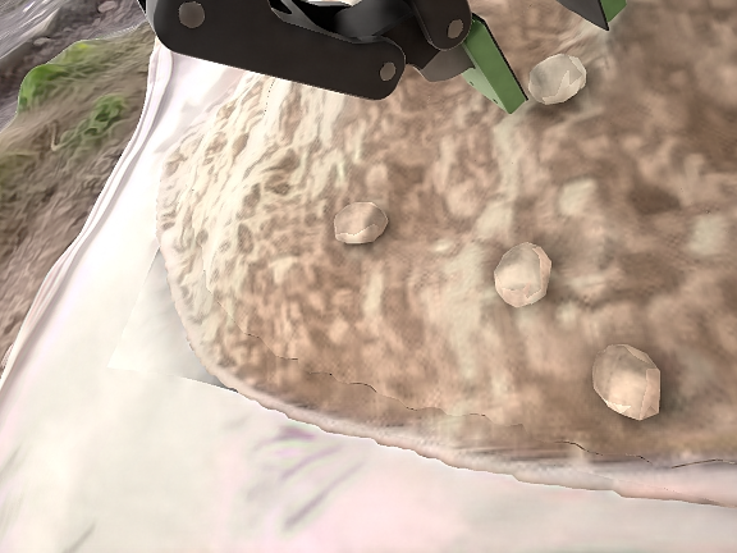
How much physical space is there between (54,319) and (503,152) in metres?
0.276

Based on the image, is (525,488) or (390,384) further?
(390,384)

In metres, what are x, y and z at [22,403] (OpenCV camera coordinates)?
(-0.181, 0.067, 0.286)

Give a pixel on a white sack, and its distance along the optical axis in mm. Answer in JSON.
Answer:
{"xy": [164, 314], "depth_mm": 267}

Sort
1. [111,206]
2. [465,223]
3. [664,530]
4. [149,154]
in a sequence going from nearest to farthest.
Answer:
[664,530] < [465,223] < [111,206] < [149,154]

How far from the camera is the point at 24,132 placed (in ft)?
1.954

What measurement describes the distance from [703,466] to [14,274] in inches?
19.13

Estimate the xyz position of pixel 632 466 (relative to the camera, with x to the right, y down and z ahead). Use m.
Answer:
(0.067, 0.049, 0.141)

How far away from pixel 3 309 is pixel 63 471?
9.62 inches

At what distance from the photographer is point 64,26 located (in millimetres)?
1054

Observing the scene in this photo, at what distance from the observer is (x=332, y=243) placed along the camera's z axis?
0.210m

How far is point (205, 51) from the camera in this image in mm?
108

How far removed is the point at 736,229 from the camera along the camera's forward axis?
150 mm

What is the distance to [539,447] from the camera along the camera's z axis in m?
0.155

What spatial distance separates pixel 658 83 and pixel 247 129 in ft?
0.664

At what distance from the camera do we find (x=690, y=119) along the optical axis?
167mm

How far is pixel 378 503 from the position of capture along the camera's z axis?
0.155 metres

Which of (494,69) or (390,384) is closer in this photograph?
(494,69)
